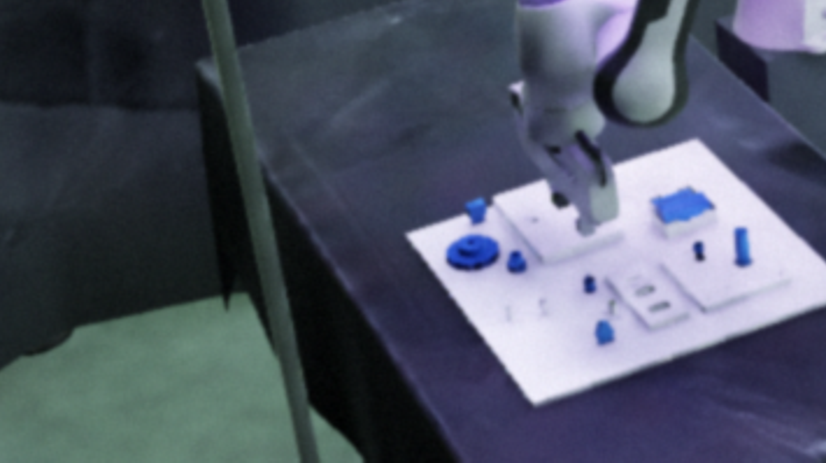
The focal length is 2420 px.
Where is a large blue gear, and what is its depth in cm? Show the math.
Pixel: (461, 257)
Edge pixels: (447, 253), (499, 253)
Span in pixels = 499 − 447 = 52 px
True span ≈ 6.1 cm
Depth = focal length × true span / span in pixels = 2420 × 6.1 / 52 = 283.9 cm
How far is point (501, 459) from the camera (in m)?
2.485
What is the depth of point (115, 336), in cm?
412.1
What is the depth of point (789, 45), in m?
3.132
